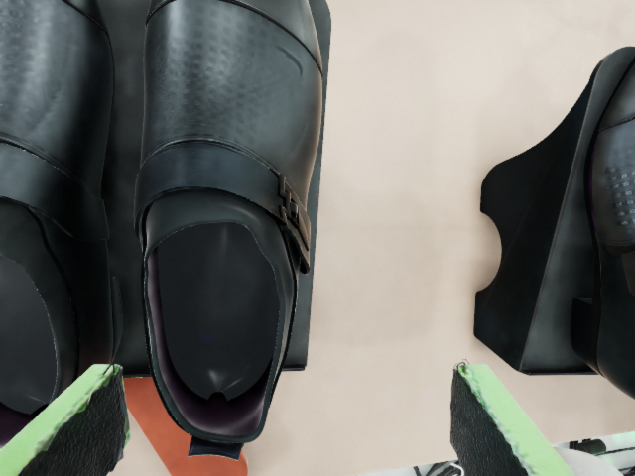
Operator: What's farther from the viewpoint: the spot at (140, 174) or the spot at (552, 321)?
(a) the spot at (552, 321)
(b) the spot at (140, 174)
Robot: a
Operator: Distance between the black stand at pixel (549, 229) and the spot at (397, 46) please
(a) 21.1 centimeters
(b) 30.0 centimeters
Robot: a
Operator: How far off is the black stand at pixel (549, 229) from whoever took this picture?
(a) 8.1 centimeters
(b) 29.0 centimeters
(c) 54.9 centimeters
(d) 15.4 centimeters
Robot: b
Operator: What is the distance between the camera and the spot at (317, 66)?
(a) 20.4 centimeters
(b) 44.6 centimeters
Robot: a
Operator: Depth reading at the spot at (395, 202)?
(a) 50.8 centimeters
(b) 35.6 centimeters
Robot: b
Operator: The spot at (69, 397) and the spot at (397, 46): how much farther off is the second one?
(a) 45.1 centimeters
(b) 27.3 centimeters
Robot: b
Operator: how far is it the spot at (69, 397) to the spot at (601, 282)
(a) 32.2 centimeters
(b) 15.8 centimeters
(c) 7.8 centimeters
Robot: a
